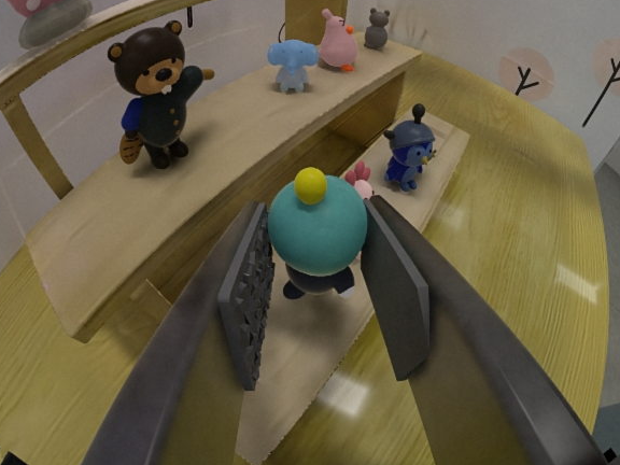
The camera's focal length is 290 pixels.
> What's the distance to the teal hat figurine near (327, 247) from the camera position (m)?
0.073
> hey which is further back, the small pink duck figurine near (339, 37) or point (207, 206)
small pink duck figurine near (339, 37)
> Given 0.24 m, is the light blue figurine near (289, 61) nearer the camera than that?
Yes
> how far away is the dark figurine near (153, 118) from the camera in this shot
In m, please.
0.087
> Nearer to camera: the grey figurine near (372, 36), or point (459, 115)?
grey figurine near (372, 36)
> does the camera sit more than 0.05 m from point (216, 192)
Yes
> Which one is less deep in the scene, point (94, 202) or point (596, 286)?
point (94, 202)
